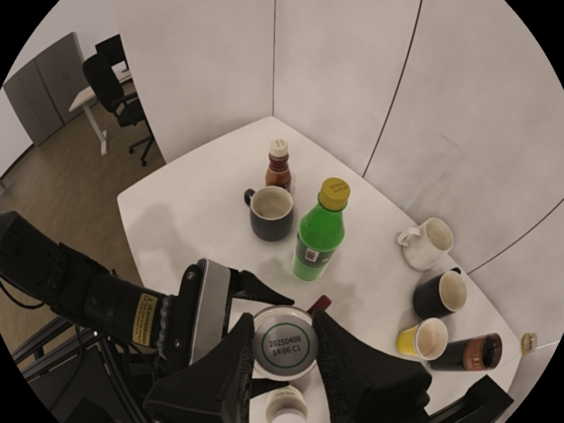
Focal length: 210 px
Query: In your own frame, how far and which ways do you need to move to touch the green soda bottle at (319, 229), in cm?
Result: right by 4.8 centimetres; up by 2.4 centimetres; forward by 13.5 centimetres
Query: How would the gripper need to translate, in its own coordinates, for its tips to touch the dark gray mug at (264, 212), in cm?
Result: left by 2.3 centimetres; up by 1.5 centimetres; forward by 37.4 centimetres
Query: Is the cola bottle at (469, 357) beyond where the jaws end up after a 2 centimetres advance along their pointing direction?
Result: yes
Query: In 3D, how far are the fingertips from the black cup at (438, 290), in cm?
Result: approx. 34.3 centimetres
Query: How would the gripper need to translate, in its own coordinates, for its tips to touch the paper cup at (428, 336), in cm?
Result: right by 27.9 centimetres; down by 19.2 centimetres; forward by 14.0 centimetres
Query: In the image from the wrist camera, what shift lines the gripper up on the cola bottle at (469, 357), in cm?
Result: right by 29.0 centimetres; down by 17.1 centimetres
